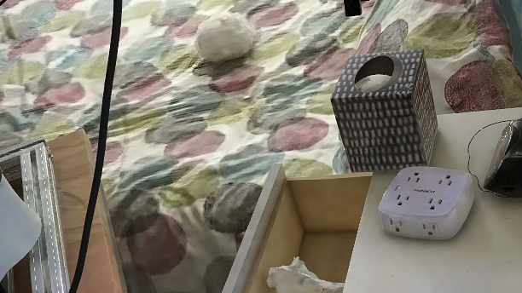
Quick check: width of the white power strip at 414,188? Reply in plain English.
0.12 m or so.
Quick one: depth of the white power strip at 414,188? Reply in plain English.
Close to 1.21 m.
